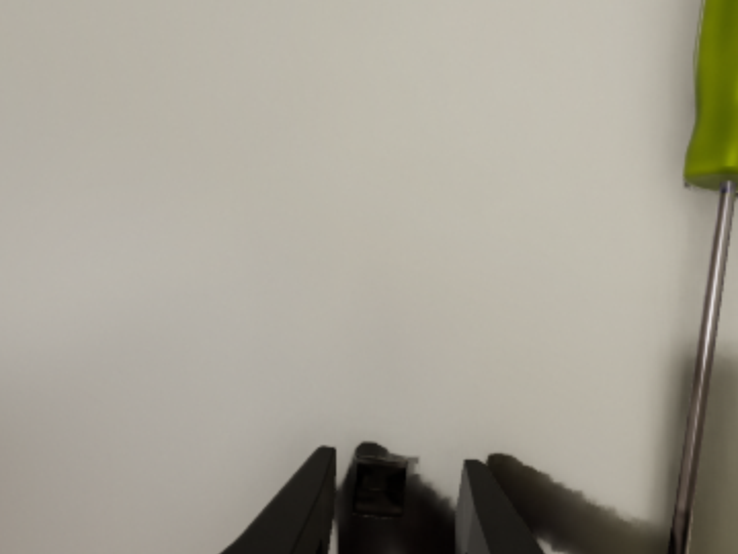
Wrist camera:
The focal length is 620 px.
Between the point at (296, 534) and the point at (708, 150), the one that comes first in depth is the point at (296, 534).
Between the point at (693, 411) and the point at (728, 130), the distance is 52 mm.
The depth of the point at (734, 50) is 112 mm.
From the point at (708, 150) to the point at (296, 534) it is 97 mm.
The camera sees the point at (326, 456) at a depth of 101 mm.
